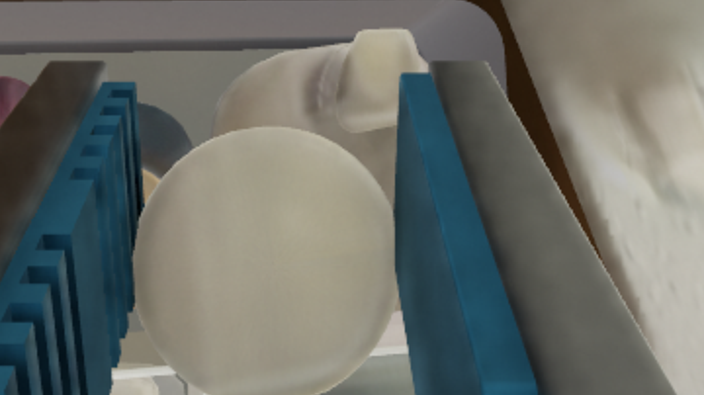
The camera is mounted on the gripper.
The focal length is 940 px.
* **jaw tip to the small off-white block distance (centimeters):** 6
